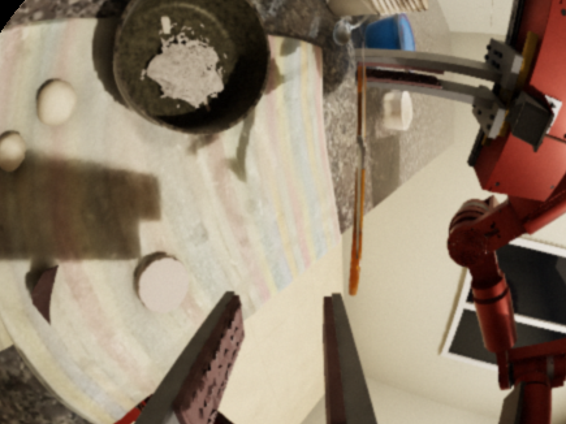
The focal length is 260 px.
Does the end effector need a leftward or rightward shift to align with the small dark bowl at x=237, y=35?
left

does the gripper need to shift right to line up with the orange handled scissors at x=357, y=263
yes

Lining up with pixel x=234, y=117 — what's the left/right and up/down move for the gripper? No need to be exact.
1 inch to the left / 3 inches up

